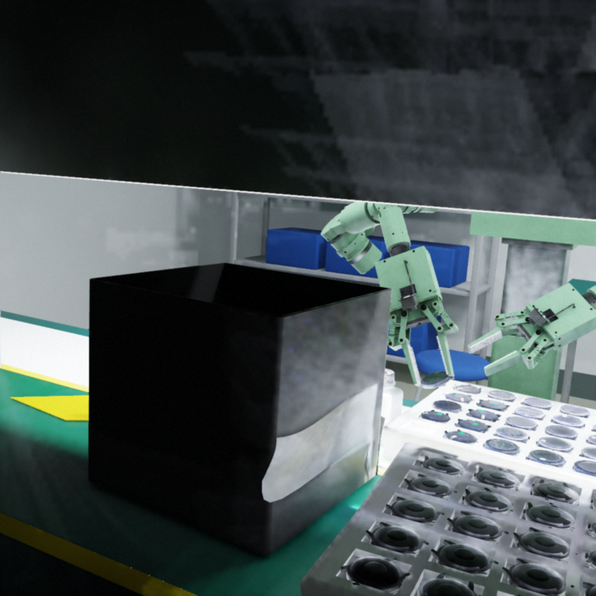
Who is nearer to the camera, the black box at (269,430) or point (320,26)?
[A] point (320,26)
[B] the black box at (269,430)
B
For this image, determine the depth of the watch case at (540,491).
[A] 46.0 cm
[B] 15.8 cm
[C] 26.9 cm
[D] 78.4 cm
D
Is point (538,318) at a shallower depth than point (315,529)?
[A] No
[B] Yes
A
Out of point (258,338) and point (395,590), which is closer in?
[A] point (395,590)
[B] point (258,338)
A
How far is the black box at (269,430) from point (538,318)?
[A] 39.7 cm
[B] 67.1 cm
B
Is it point (179,418) or point (520,380) that's closer to the camera?
[A] point (179,418)
[B] point (520,380)
A
